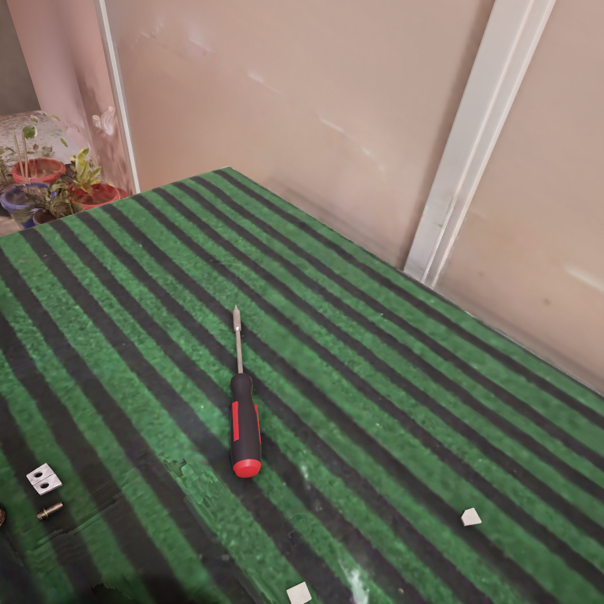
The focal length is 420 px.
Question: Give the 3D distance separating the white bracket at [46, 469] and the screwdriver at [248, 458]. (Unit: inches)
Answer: 6.9 inches

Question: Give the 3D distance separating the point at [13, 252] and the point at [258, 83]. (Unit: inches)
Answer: 22.0 inches

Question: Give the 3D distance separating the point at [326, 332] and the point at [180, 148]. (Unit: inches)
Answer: 37.2 inches

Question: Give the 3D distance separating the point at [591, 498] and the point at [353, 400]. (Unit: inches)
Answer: 9.4 inches

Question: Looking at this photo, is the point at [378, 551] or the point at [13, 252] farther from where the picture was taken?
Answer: Farther: the point at [13, 252]

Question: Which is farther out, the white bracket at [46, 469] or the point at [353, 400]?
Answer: It's the point at [353, 400].

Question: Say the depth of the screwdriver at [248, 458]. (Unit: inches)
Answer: It's 14.3 inches away.

